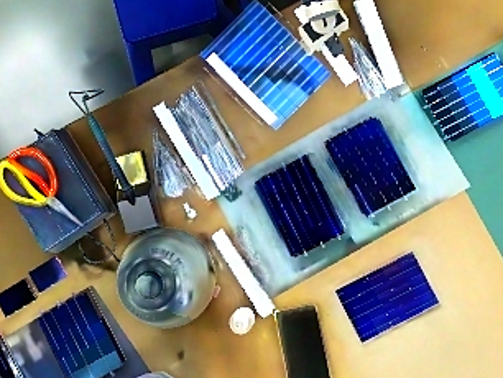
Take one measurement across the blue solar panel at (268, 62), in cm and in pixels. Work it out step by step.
True size ≈ 21.8 cm
Endpoints: (230, 23), (306, 100)
Apparent size = √((306 − 230)² + (100 − 23)²) = 108 px
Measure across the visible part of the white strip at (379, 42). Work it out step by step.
True size ≈ 18.1 cm
Endpoints: (364, 0), (395, 85)
Apparent size = √((395 − 364)² + (85 − 0)²) = 90 px
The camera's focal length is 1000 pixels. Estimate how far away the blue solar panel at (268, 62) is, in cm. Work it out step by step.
Depth = focal length × true size ÷ apparent size = 1000 × 21.8 ÷ 108 = 201.9 cm
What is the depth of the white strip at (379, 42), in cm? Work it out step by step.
Depth = focal length × true size ÷ apparent size = 1000 × 18.1 ÷ 90 = 201.1 cm
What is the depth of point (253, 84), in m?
2.003
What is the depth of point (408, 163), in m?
1.963
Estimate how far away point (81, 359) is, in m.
1.960
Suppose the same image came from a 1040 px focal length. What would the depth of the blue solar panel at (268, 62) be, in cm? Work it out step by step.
Depth = focal length × true size ÷ apparent size = 1040 × 21.8 ÷ 108 = 209.9 cm
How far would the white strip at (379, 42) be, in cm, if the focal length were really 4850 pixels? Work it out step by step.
Depth = focal length × true size ÷ apparent size = 4850 × 18.1 ÷ 90 = 975.4 cm
